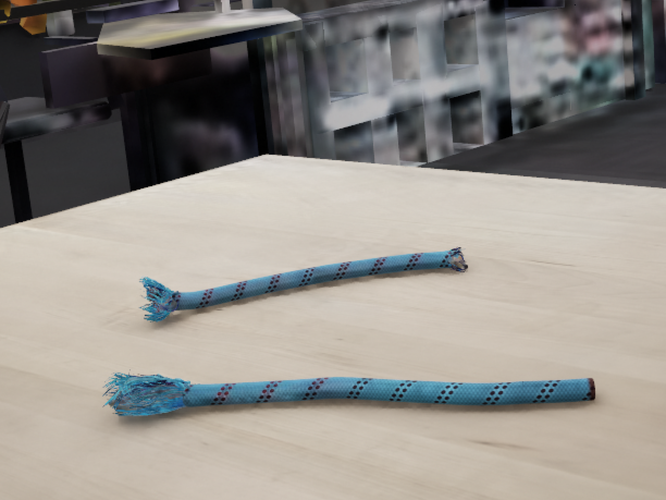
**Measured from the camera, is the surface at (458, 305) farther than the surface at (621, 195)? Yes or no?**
no

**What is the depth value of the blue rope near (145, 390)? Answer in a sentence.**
The depth is 853 mm.

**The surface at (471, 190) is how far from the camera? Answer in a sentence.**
It's 1355 mm away.

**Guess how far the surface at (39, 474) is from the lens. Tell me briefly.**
Roughly 791 mm from the viewpoint.

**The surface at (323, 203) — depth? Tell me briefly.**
About 1361 mm from the camera.

